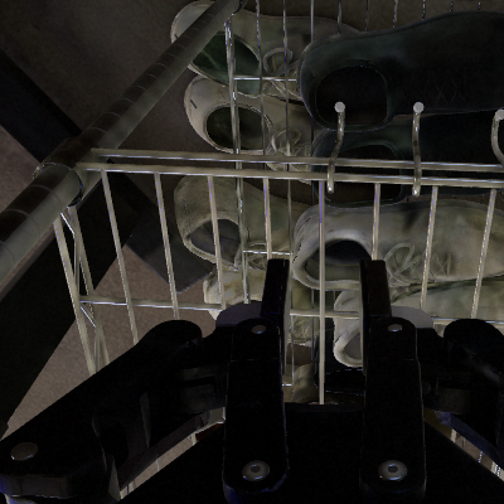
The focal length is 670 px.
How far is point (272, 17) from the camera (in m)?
0.878
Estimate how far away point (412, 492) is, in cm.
12.0
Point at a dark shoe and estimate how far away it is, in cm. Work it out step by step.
Location: (421, 51)
Endpoints: (425, 19), (441, 114)
Size in pixels = √((441 - 425)² + (114 - 19)²) = 96 px
True size ≈ 10.0 cm
Depth = focal length × true size / size in pixels = 670 × 10.0 / 96 = 69.8 cm
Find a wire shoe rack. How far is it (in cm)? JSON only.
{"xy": [57, 177], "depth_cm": 35.7}
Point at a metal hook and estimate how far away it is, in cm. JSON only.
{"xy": [339, 106], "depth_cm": 38.7}
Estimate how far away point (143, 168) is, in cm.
36.5
